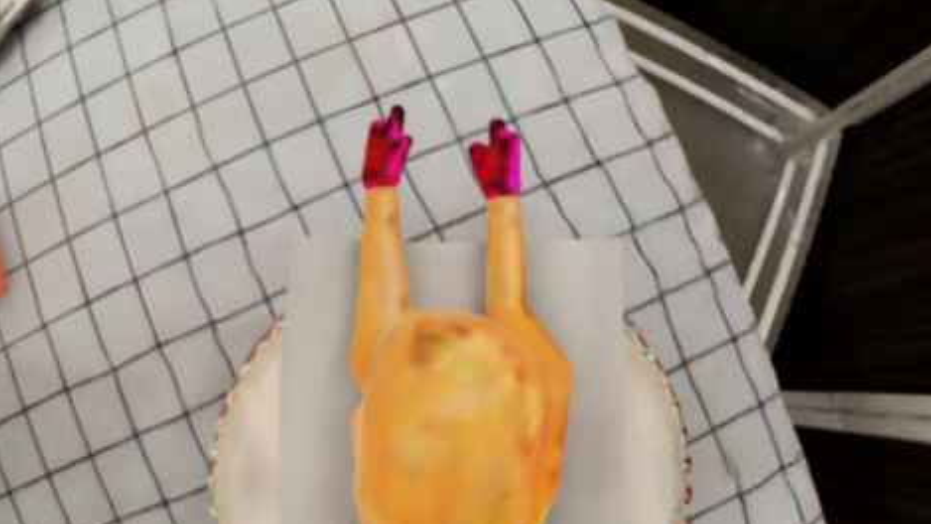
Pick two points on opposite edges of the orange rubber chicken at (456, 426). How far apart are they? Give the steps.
Real size: about 7.7 cm
Endpoints: (351, 420), (565, 434)
Apparent size = sqrt((565 - 351)^2 + (434 - 420)^2) = 214 px
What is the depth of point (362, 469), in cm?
22.1
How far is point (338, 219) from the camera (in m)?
0.409
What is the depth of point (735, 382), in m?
0.409
